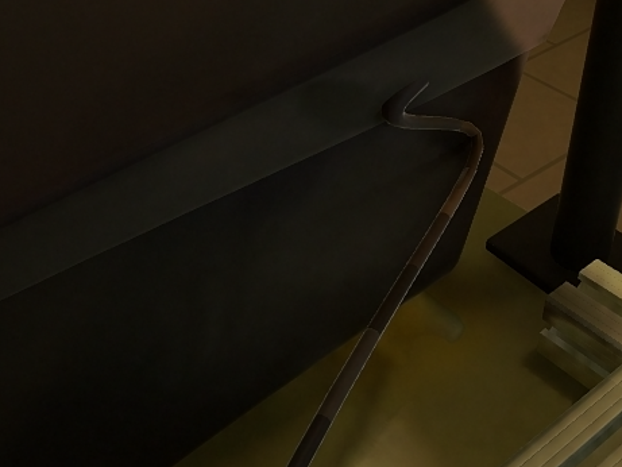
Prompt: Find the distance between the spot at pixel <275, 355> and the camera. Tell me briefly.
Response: Close to 38.3 cm.

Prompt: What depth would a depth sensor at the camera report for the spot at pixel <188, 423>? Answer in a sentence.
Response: That's 36.5 cm.

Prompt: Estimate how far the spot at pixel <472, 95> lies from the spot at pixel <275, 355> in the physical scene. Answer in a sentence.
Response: My estimate is 13.9 cm.

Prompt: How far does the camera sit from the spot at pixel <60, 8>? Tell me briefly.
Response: Close to 29.9 cm.

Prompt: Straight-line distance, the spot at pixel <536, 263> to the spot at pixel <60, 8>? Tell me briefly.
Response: Best guess: 27.0 cm.

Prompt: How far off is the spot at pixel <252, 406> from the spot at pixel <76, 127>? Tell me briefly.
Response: 18.3 cm

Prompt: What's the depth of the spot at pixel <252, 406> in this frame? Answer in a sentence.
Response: That's 39.2 cm.

